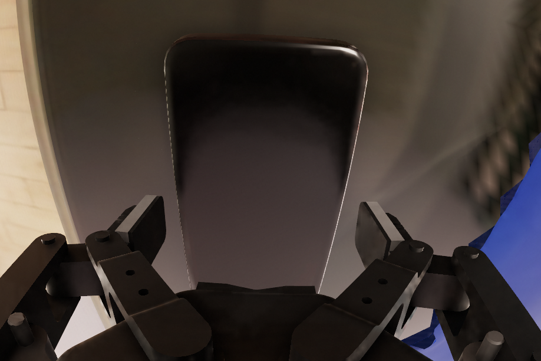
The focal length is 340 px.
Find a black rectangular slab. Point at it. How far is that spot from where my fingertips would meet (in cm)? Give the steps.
Where the fingertips would meet: pixel (260, 214), depth ≈ 15.0 cm
Black rectangular slab: pixel (254, 202), depth ≈ 15.4 cm
Forward = object depth − fingertip depth = 15.4 − 15.0 = 0.4 cm
Right of the fingertips ≈ -0.3 cm
Down from the fingertips ≈ -0.5 cm
Distance = √(forward² + right² + down²) = √(0.4² + (-0.3)² + (-0.5)²) = 0.7 cm
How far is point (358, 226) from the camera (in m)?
0.141
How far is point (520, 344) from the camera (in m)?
0.051
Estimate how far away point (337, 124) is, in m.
0.133
